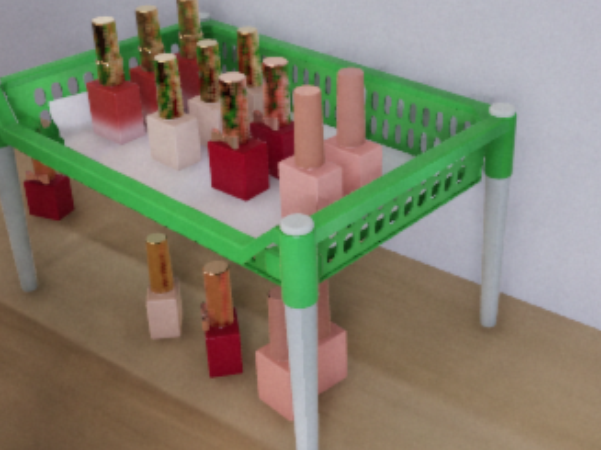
The camera is separated from the green rack at <300, 294> by 46.9 cm.
The segment joining the dark red bottle at <250, 164> and the red gradient bottle at <113, 107> has a length of 12.7 cm.
The depth at the point at <81, 281> is 72.6 cm.
The camera is separated from the pale bottle at <175, 146> by 60.4 cm.
The camera sees the point at <70, 52> at a depth of 91.6 cm.
